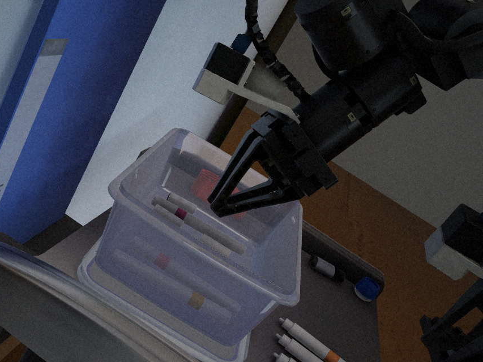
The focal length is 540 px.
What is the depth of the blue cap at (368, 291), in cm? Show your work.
Actual size ≈ 3.1 cm
Endpoints: (358, 281), (375, 297)
Size in pixels = √((375 - 358)² + (297 - 281)²) = 23 px
Distance from the camera = focal length × actual size / size in pixels = 540 × 3.1 / 23 = 72.8 cm
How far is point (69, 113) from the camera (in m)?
0.526
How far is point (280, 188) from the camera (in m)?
0.464
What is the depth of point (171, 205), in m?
0.632
